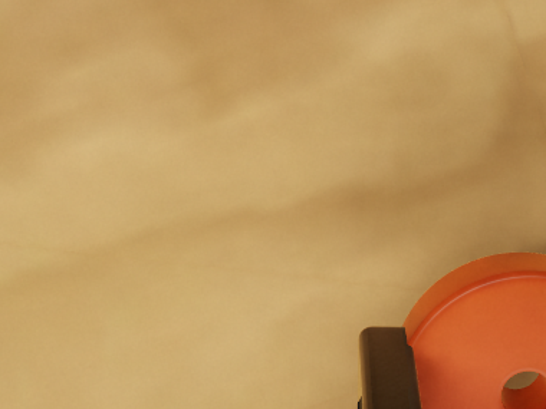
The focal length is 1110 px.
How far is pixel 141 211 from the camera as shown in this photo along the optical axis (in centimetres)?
19.1

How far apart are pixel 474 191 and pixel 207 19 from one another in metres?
0.053

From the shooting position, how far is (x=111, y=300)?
0.642ft

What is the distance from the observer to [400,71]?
18.2cm

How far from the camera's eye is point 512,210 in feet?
0.615

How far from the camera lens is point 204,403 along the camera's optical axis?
7.87 inches

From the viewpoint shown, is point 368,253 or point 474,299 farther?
point 368,253

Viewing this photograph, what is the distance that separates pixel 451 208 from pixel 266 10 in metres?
0.046

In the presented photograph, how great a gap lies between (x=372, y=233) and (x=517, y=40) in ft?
0.133

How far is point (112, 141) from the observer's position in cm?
18.8

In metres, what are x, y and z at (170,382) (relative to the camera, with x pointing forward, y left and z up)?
(0.199, 0.018, -0.032)

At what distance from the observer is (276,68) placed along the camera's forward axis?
183 millimetres

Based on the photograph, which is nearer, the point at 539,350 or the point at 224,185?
the point at 539,350

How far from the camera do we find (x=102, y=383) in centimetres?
20.0

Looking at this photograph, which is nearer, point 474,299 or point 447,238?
point 474,299

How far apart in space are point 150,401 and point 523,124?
0.270ft

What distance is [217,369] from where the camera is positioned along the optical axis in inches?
7.80

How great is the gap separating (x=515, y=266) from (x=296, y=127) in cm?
4.8

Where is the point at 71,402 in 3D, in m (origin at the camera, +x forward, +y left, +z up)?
(0.201, 0.036, -0.036)

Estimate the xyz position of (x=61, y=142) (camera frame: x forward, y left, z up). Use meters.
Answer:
(0.189, 0.036, 0.010)
